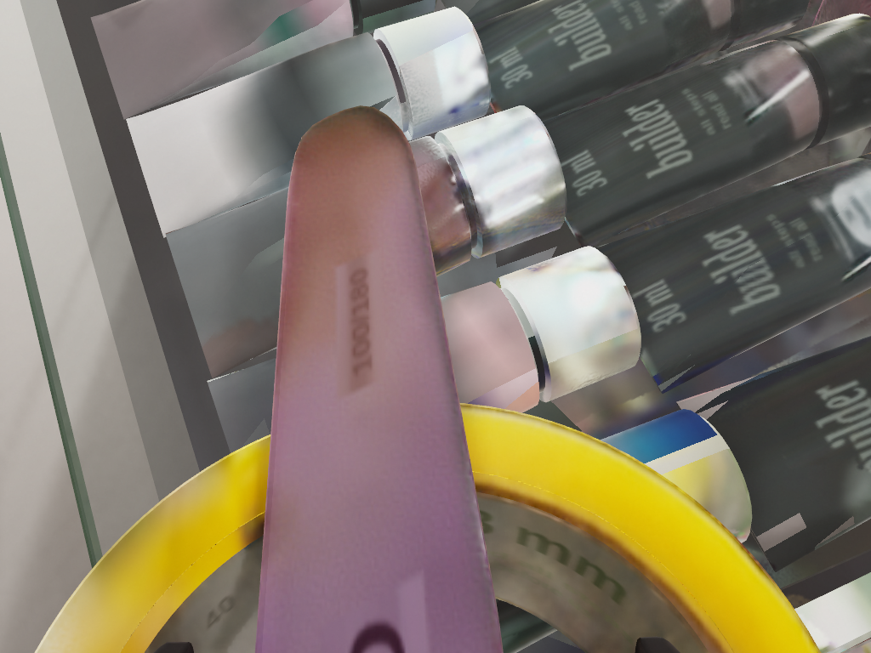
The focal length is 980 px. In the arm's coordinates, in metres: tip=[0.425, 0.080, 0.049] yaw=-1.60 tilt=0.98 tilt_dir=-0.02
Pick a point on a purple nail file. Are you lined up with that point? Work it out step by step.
Purple nail file: at (344, 584)
Spot straight below the gripper: below the image
Error right in the image ≈ -0.008 m
Error up in the image ≈ 0.010 m
Image right, in the arm's axes = (cos(yaw), sin(yaw)) = (cos(-1.60), sin(-1.60)) = (-0.029, -1.000)
Image up, in the arm's axes = (-sin(yaw), cos(yaw)) = (1.000, -0.029)
Move = error right × image right + error up × image up = -0.008 × (-0.029, -1.000) + 0.010 × (1.000, -0.029) = (0.010, 0.008) m
Goal = tip + move = (0.425, 0.080) + (0.010, 0.008) = (0.435, 0.088) m
Length of the move = √(0.010² + 0.008²) = 0.013 m
Lined up (within 0.02 m)? 0.013 < 0.02, so yes
